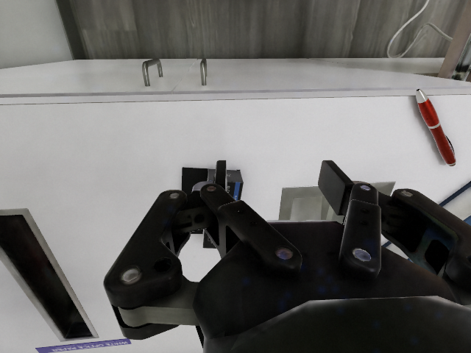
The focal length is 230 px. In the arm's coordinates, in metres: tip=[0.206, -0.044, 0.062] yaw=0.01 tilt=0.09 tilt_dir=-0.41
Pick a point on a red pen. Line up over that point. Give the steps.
Red pen: pixel (426, 106)
Where the gripper would land: (250, 125)
Gap right in the image ≈ 0.199 m
Gap up in the image ≈ 0.021 m
Image right, in the arm's axes = (cos(yaw), sin(yaw)) = (cos(0.01), sin(0.01)) = (1.000, 0.010)
Image up, in the arm's axes = (-sin(yaw), cos(yaw)) = (-0.010, 1.000)
Move = gap right * image right + gap up * image up = 0.199 * (1.000, 0.010) + 0.021 * (-0.010, 1.000) = (0.199, 0.023) m
Goal = tip + move = (0.206, -0.044) + (0.199, 0.023) = (0.405, -0.021) m
Length of the move = sqrt(0.199^2 + 0.023^2) = 0.200 m
Already lined up (within 0.02 m)? 0.200 >= 0.02, so no
